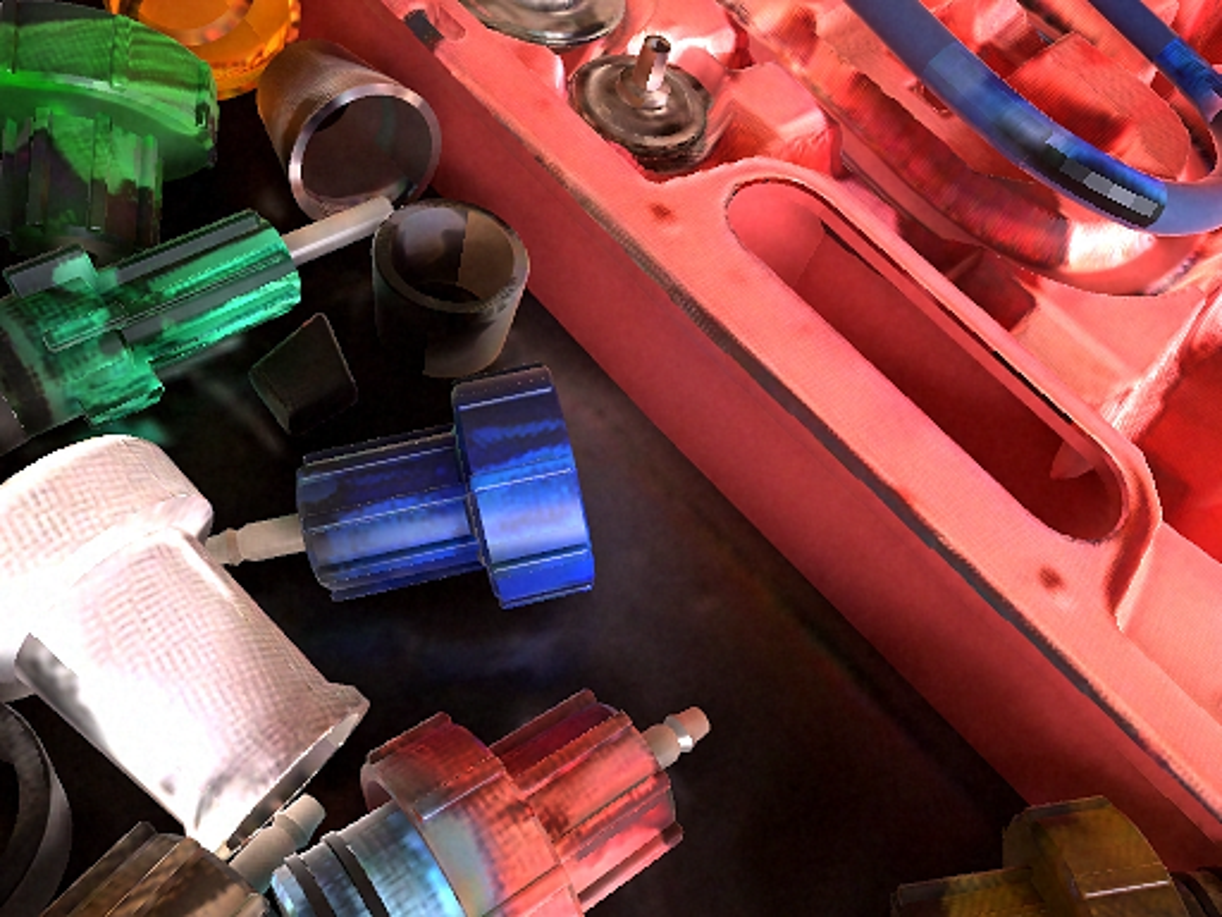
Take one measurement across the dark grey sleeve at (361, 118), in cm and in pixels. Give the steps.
Physical span ~ 4.2 cm
Edges: (277, 155), (418, 95)
Span in the image = sqrt((418 - 277)**2 + (155 - 95)**2) = 153 px
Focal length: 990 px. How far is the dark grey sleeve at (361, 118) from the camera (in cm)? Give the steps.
Distance = focal length * physical span / span in the image = 990 * 4.2 / 153 = 27.2 cm
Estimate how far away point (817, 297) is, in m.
0.30
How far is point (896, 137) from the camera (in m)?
0.32
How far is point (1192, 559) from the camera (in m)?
0.24
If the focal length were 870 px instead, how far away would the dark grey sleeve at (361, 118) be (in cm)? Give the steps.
Distance = focal length * physical span / span in the image = 870 * 4.2 / 153 = 23.9 cm
